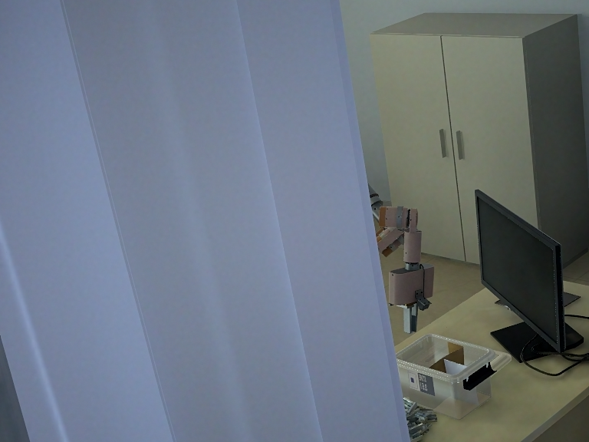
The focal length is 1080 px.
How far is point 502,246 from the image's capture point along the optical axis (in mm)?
3042

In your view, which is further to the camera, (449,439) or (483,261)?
(483,261)

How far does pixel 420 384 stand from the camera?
2788mm

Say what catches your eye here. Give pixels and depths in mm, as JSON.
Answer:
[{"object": "black monitor", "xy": [524, 278], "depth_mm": 2933}]

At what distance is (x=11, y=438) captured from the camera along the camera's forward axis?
1632mm

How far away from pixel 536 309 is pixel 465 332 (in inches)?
12.90

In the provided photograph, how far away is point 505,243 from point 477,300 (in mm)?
395

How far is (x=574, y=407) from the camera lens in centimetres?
286.6

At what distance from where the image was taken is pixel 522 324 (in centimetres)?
314.4

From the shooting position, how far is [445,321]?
3.266 meters

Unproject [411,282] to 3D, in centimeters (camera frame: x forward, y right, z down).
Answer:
(274.2, 29.8, 15.5)

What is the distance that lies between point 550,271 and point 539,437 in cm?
42.6

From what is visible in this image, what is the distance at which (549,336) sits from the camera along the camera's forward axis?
2.845m

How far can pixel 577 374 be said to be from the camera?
9.374 feet

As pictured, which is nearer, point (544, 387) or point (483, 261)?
point (544, 387)

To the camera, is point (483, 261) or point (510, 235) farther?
point (483, 261)

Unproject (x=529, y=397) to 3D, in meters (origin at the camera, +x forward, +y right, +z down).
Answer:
(2.784, 0.609, 0.458)

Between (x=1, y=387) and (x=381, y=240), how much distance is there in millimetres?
1594
